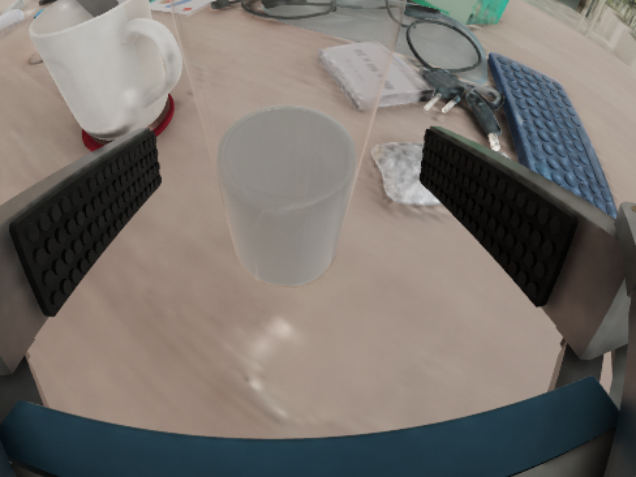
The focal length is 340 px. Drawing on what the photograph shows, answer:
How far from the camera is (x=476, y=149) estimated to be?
84mm

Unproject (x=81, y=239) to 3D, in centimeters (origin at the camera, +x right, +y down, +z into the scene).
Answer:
(-5.0, 0.1, 6.0)

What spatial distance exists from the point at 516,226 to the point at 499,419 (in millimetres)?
57

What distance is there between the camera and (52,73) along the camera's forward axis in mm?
157

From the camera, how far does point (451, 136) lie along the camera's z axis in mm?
98

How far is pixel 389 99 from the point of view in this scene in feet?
0.883

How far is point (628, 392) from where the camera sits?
16mm

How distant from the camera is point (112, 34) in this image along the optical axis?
0.150 metres

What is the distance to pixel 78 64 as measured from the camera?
0.151 m

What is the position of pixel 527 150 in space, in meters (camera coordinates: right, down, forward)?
(0.180, -0.071, 0.248)

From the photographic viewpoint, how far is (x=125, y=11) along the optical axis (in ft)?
0.479

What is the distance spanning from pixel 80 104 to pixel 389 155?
0.732 ft

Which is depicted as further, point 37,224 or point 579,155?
point 579,155

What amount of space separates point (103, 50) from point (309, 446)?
0.733 ft

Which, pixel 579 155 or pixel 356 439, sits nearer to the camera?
pixel 356 439

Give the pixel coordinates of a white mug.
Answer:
[117,99]

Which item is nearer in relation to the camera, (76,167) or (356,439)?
(356,439)

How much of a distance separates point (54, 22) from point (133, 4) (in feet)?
0.276

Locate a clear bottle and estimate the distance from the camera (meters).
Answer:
(280,99), 0.072 meters
